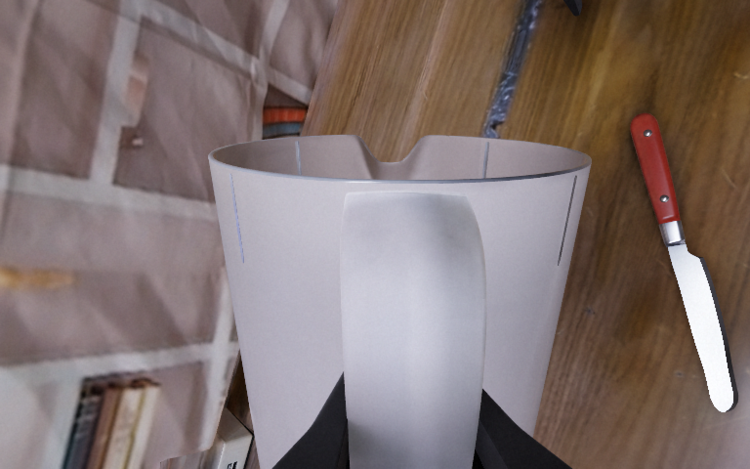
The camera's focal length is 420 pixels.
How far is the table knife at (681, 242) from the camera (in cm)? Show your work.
True span: about 21.1 cm
Endpoints: (642, 113), (732, 409)
Span in the image = sqrt((732 - 642)^2 + (409 - 113)^2) = 309 px
Distance = focal length * true span / span in the image = 420 * 21.1 / 309 = 28.7 cm
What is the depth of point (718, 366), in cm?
28.3
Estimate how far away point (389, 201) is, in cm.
11.1
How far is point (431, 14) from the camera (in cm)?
46.2
